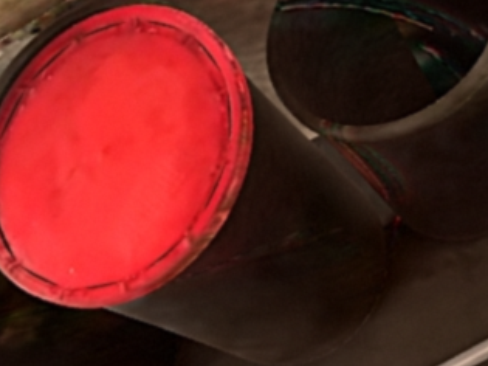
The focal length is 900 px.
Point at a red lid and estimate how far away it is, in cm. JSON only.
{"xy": [134, 172], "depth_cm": 29.0}
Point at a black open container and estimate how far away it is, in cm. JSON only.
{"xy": [408, 113], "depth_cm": 42.6}
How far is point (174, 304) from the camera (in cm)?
31.8
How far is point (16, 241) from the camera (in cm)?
30.6
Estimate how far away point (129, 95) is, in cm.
30.1
